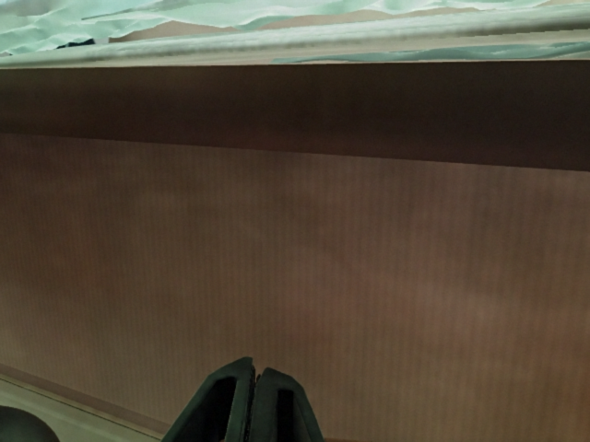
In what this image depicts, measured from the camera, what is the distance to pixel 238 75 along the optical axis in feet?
0.279

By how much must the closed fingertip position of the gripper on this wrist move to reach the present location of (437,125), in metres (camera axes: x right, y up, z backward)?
(0.027, 0.044, 0.020)

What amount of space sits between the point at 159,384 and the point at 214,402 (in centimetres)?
20.0

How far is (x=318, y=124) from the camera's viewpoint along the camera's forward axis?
0.081 meters

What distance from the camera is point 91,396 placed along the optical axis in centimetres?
29.5

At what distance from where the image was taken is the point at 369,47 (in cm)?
9.2

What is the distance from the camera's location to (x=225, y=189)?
0.220 metres

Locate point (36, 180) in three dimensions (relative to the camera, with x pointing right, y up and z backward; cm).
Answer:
(-13.9, 2.2, -27.3)

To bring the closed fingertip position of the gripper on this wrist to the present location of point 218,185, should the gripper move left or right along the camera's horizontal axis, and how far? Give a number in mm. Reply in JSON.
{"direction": "left", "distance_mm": 27}

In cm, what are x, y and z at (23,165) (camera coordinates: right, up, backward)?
(-14.7, 3.0, -27.5)

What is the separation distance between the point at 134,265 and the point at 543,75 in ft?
0.735

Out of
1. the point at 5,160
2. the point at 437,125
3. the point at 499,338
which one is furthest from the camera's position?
the point at 5,160

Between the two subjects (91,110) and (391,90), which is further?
(91,110)

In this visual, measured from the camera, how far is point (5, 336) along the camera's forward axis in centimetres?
31.9

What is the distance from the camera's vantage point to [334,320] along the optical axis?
0.211 meters

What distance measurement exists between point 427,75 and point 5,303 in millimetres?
318

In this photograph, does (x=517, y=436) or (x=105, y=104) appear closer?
(x=105, y=104)

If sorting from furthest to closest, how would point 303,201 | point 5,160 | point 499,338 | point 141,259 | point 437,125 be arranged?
1. point 5,160
2. point 141,259
3. point 303,201
4. point 499,338
5. point 437,125

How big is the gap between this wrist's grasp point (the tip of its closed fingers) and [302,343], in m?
0.130

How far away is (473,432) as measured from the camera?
195mm

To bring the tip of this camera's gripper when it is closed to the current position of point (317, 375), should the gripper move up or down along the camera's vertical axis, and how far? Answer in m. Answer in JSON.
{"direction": "down", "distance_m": 0.036}

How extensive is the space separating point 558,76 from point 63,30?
13.7 cm

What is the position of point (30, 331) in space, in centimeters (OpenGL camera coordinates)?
(-15.9, -6.6, -30.6)

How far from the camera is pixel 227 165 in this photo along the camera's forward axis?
0.217m

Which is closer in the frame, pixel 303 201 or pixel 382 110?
pixel 382 110

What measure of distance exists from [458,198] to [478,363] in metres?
0.062
